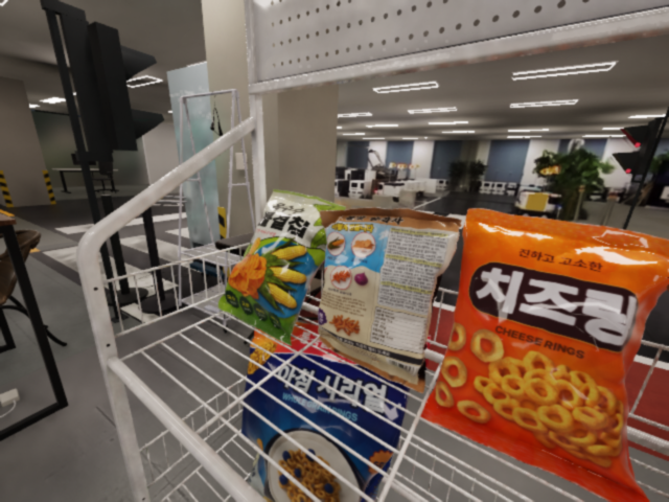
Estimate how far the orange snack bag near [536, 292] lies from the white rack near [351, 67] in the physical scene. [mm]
About 312 millimeters.
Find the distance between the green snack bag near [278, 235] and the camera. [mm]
About 397 millimeters.
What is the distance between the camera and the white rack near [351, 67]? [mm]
About 328 millimeters.
